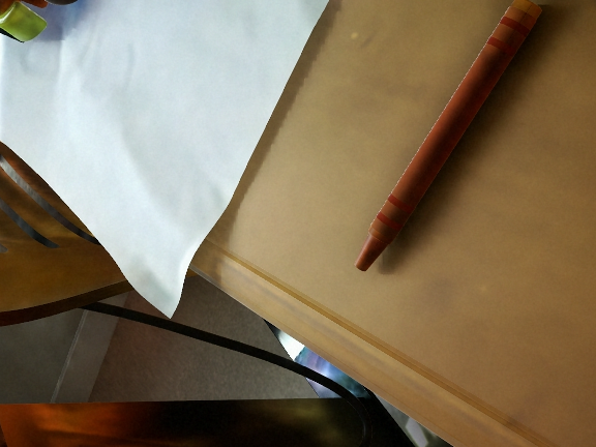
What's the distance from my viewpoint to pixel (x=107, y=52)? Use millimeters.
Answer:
~313 mm
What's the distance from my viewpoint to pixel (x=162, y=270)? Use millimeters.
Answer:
~256 mm
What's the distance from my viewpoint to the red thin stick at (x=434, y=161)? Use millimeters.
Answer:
~184 mm
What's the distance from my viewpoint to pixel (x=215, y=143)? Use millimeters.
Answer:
~251 mm
